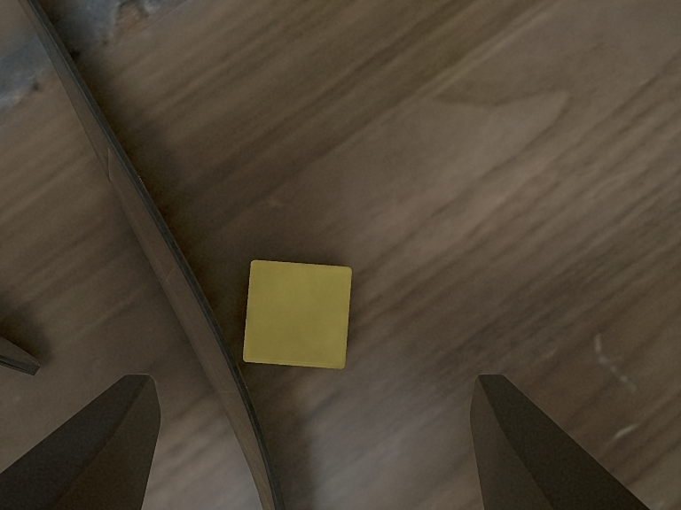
Question: Is the spot at pixel column 569, row 462 more in the foreground than the spot at pixel column 123, row 284? Return JSON.
Answer: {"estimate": true}

Question: What's the camera's distance to the spot at pixel column 338, row 464 in cm? Roughly is fine. Return JSON.
Answer: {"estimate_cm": 16}

Question: Let me know the depth of the dark belt at column 214, row 355. I need it in cm. Roughly is fine. Return JSON.
Answer: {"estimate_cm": 14}

Question: Could you check if the spot at pixel column 251, row 42 is closer to the camera than 7 cm? Return JSON.
Answer: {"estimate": false}

Question: the depth at the spot at pixel column 605, row 290 in cm? Roughly is fine. Return JSON.
Answer: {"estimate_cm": 16}

Question: How far back from the lens is the spot at pixel column 44, row 292 in cm? Roughly is fine. Return JSON.
Answer: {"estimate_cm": 16}

